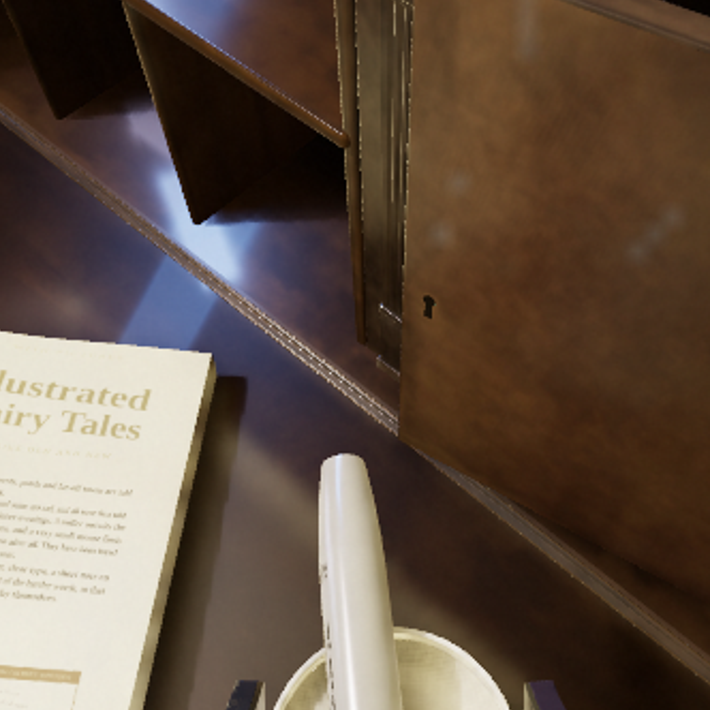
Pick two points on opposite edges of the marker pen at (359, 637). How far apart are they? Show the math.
True span ≈ 1.6 cm
Opposite edges: (325, 640), (393, 636)
Span in the image = √((393 − 325)² + (640 − 636)²) = 68 px
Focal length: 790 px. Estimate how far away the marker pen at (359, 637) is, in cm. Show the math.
Depth = focal length × true span / span in the image = 790 × 1.6 / 68 = 18.6 cm
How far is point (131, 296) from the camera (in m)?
0.404
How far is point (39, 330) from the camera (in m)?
0.395
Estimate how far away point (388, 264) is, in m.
0.311
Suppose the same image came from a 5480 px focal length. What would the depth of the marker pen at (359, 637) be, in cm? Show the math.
Depth = focal length × true span / span in the image = 5480 × 1.6 / 68 = 128.9 cm
